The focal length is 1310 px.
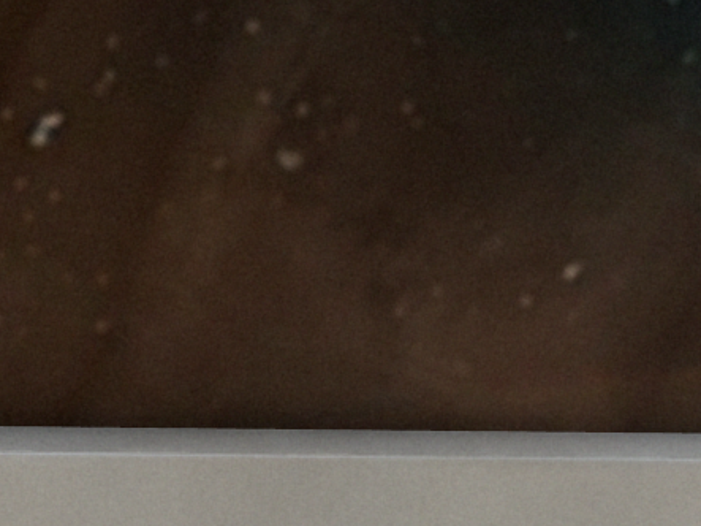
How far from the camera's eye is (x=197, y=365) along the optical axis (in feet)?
0.856

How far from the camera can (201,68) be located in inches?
9.93

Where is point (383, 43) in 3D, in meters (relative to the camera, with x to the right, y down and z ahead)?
(0.006, -0.043, 0.256)

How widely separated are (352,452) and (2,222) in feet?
0.265

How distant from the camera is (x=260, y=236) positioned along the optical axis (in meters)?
0.259

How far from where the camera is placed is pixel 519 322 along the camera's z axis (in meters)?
0.267

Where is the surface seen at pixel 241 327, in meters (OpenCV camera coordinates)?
(-0.022, 0.013, 0.261)

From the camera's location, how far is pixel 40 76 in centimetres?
24.9

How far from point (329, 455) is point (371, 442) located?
0.039 feet

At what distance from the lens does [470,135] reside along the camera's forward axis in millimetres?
260

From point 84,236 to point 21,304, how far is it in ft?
0.061

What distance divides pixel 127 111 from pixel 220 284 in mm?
39

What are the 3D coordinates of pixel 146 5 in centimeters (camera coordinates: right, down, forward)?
(-3.9, -5.0, 24.9)

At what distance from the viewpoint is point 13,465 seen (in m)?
0.242

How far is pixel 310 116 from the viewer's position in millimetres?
256

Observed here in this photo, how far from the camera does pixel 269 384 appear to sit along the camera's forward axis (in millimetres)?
263
